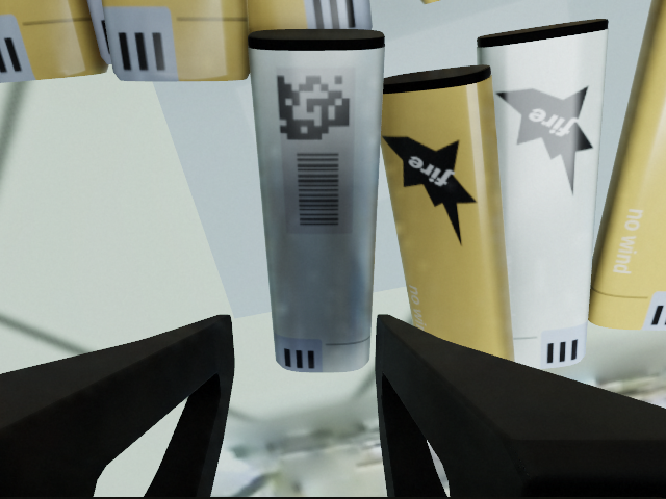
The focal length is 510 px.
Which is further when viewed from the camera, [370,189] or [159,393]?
[370,189]

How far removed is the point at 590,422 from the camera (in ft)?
0.13

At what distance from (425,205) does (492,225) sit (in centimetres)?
1.4

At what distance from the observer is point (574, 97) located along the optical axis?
102mm

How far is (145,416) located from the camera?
65 mm

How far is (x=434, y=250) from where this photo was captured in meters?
0.11

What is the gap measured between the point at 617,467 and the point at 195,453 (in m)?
0.07

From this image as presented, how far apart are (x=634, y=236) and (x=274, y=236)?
7.9 centimetres

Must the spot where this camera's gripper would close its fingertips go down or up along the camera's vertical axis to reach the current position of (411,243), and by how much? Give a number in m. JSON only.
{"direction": "up", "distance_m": 0.022}

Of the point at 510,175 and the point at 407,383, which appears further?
the point at 510,175

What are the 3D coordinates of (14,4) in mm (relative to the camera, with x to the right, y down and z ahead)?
(-60, -46, 95)

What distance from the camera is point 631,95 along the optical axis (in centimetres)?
10.2

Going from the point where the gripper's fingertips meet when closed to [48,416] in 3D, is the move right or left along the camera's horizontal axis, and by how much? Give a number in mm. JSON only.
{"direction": "left", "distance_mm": 19}

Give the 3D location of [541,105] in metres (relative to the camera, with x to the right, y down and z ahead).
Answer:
(0.042, -0.029, 0.102)

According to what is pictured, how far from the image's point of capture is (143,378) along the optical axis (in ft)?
0.21

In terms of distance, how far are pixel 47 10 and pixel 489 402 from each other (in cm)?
10.3

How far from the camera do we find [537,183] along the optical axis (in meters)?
0.11

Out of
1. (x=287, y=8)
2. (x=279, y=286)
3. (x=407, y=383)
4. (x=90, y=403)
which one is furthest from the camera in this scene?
(x=279, y=286)

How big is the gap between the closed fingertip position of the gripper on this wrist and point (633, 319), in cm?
8.0

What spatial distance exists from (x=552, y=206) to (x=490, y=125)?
0.03m

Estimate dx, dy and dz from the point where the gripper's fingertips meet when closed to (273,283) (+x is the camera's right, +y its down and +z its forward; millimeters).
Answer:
(-7, -13, 3)

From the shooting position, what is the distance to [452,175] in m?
0.10

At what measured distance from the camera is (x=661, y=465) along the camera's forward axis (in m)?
0.04

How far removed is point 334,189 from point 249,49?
0.100ft

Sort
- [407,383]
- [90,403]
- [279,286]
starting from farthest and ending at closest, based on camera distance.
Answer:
[279,286] → [407,383] → [90,403]

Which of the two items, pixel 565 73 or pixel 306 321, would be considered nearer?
pixel 565 73

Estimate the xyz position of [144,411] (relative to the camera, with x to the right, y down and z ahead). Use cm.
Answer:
(-2.4, 2.1, 6.5)
